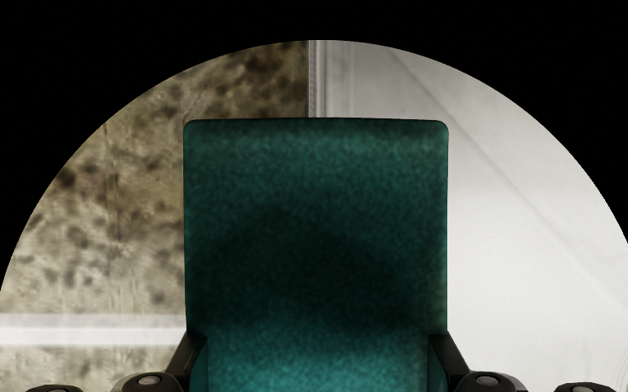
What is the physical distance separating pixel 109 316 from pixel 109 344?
1.1cm

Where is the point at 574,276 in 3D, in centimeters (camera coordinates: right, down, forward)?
(16.6, 5.1, 40.3)

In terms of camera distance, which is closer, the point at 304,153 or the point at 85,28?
the point at 85,28

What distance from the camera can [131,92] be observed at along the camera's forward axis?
17 mm

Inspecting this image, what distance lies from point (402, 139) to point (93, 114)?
153 mm

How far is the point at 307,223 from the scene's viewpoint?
169mm

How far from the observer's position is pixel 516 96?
17mm

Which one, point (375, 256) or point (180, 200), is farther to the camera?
point (180, 200)

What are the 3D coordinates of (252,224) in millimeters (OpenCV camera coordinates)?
(-16, 8, 168)

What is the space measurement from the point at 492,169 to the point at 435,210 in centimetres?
23.8

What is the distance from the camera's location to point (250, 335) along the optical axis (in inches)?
6.77

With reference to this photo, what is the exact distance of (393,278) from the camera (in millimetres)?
171

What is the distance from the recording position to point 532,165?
39.3 centimetres

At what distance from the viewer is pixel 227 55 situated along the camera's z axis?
0.231 meters

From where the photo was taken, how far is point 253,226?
168 millimetres

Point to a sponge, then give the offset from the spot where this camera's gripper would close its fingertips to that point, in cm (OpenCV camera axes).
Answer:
[336,235], offset (0.5, -3.6, -2.0)

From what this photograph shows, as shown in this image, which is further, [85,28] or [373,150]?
[373,150]

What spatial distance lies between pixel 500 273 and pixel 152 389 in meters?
0.309
